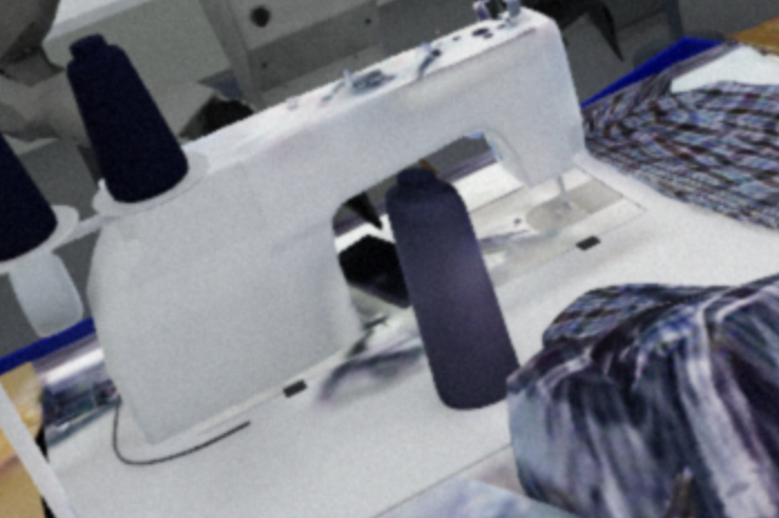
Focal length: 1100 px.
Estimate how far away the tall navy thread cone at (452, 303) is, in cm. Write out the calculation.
True span ≈ 23.7 cm
Edges: (408, 169), (487, 406)
Apparent span = √((487 - 408)² + (406 - 169)²) = 250 px
Distance = focal length × true span / apparent span = 1100 × 23.7 / 250 = 104.3 cm
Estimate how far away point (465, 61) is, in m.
1.141
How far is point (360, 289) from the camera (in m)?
1.274
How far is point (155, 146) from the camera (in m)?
0.812
